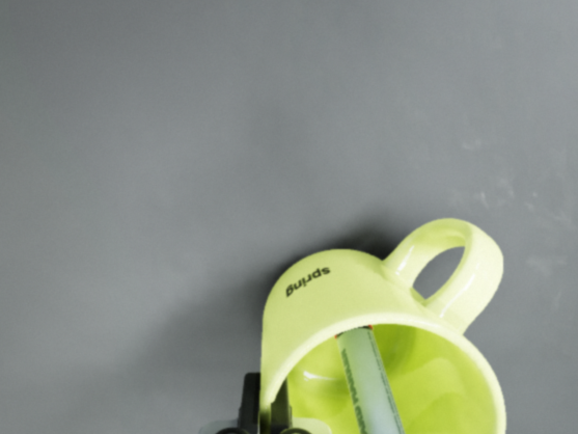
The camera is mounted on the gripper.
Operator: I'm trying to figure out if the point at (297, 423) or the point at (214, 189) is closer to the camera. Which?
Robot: The point at (297, 423).
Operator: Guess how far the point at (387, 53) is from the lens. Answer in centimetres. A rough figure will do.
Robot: 23 centimetres.
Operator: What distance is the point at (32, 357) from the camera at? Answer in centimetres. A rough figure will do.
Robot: 25 centimetres.
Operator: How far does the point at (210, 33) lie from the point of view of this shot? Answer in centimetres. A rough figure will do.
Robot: 22 centimetres.
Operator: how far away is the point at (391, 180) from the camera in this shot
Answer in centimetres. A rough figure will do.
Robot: 24 centimetres.
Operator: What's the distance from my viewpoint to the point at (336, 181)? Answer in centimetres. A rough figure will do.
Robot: 24 centimetres.
